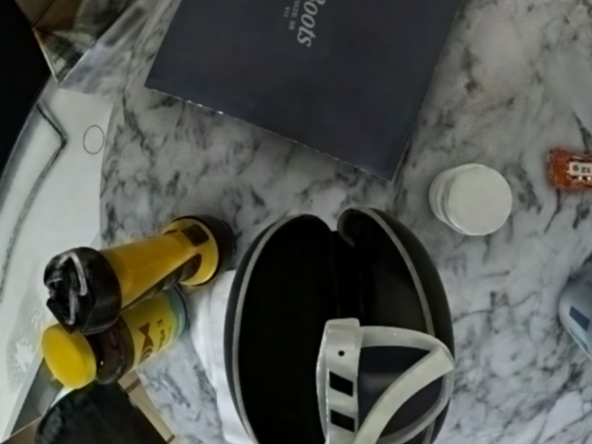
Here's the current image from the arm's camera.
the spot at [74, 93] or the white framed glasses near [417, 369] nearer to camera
the white framed glasses near [417, 369]
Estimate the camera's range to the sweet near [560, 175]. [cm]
approximately 29 cm
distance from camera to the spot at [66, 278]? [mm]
approximately 200 mm
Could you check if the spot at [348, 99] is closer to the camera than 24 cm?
nope
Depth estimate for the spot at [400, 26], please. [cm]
approximately 30 cm
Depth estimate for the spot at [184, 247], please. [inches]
approximately 12 in
